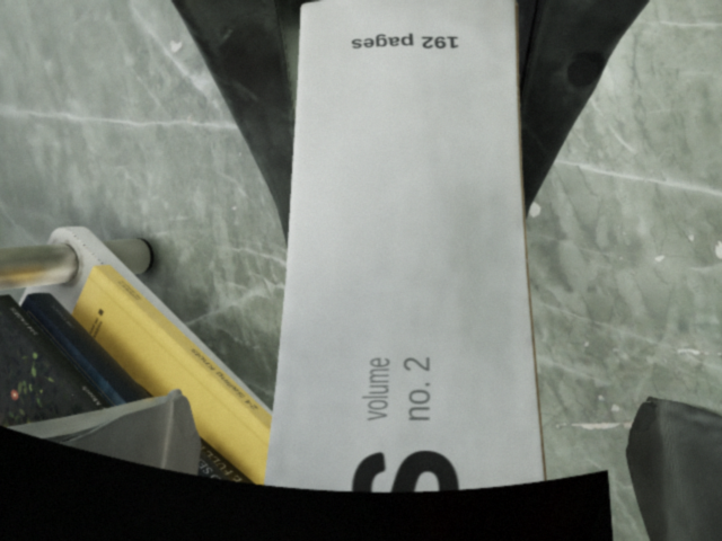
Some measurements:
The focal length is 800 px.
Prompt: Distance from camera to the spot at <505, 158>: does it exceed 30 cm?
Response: no

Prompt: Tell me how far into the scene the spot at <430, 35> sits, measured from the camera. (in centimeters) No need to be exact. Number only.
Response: 14

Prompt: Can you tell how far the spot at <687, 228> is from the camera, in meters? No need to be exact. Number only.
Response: 0.39

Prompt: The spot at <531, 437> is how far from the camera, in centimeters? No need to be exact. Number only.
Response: 11

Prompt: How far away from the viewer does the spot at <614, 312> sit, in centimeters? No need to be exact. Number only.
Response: 41

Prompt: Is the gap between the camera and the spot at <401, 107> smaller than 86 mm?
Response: no

